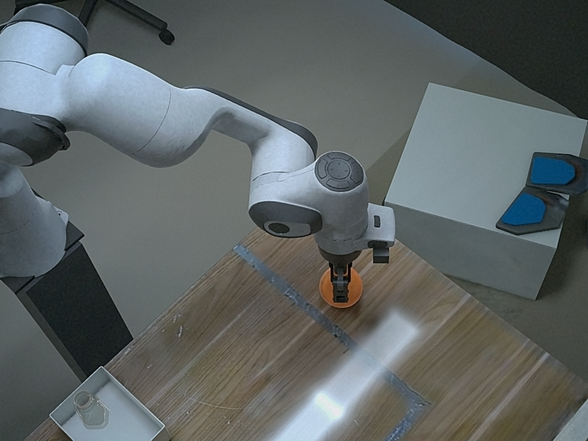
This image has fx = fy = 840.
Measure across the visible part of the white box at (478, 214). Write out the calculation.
Actual span ≈ 54.0 cm
Endpoints: (460, 278), (512, 102)
Span in pixels = √((512 - 460)² + (278 - 102)²) = 184 px
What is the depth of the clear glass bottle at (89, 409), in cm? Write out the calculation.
Actual span ≈ 4.7 cm
Endpoints: (80, 420), (100, 399)
Span in pixels = √((100 - 80)² + (420 - 399)²) = 29 px
Depth = focal length × actual span / span in pixels = 840 × 4.7 / 29 = 136.1 cm
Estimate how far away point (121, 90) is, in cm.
103.1
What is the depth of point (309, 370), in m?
1.467
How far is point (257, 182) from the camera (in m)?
1.240
